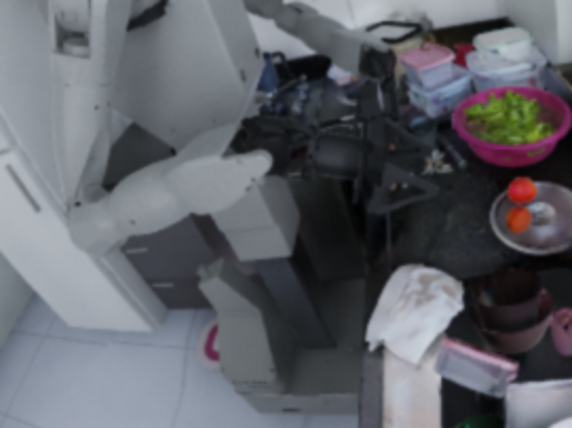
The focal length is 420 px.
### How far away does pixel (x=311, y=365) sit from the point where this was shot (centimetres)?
142.5 cm

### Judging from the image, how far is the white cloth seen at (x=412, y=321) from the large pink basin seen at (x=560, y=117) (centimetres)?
67.9 cm

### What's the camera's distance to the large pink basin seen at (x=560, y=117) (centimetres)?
90.0 cm

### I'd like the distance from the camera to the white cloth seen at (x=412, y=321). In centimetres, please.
68.5 cm

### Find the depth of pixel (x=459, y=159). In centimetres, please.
98.8 cm

